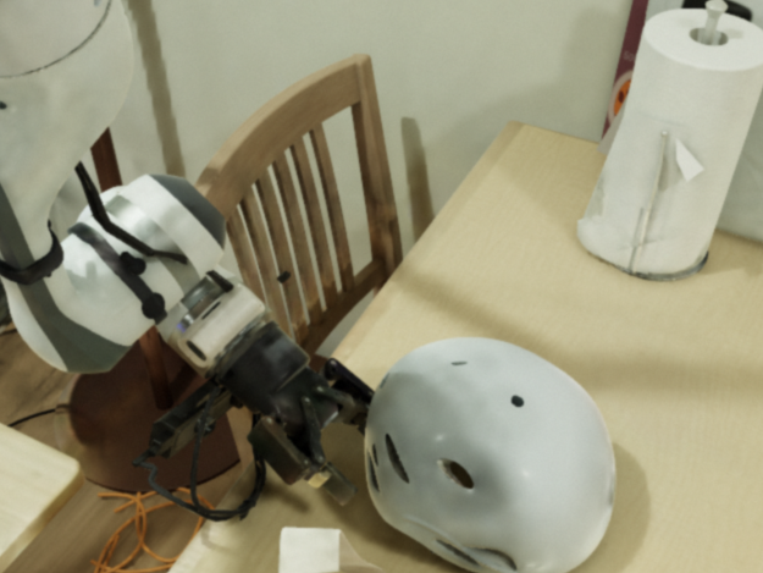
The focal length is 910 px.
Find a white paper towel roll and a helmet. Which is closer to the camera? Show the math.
White paper towel roll: at (715, 106), depth ≈ 96.7 cm
Helmet: at (526, 428), depth ≈ 77.5 cm
Compare the depths: 77.5 < 96.7
Closer to the camera: helmet
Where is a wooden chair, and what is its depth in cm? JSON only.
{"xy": [277, 122], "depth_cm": 118.8}
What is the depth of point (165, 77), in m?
1.611
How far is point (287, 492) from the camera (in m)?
0.887
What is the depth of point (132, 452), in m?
1.854
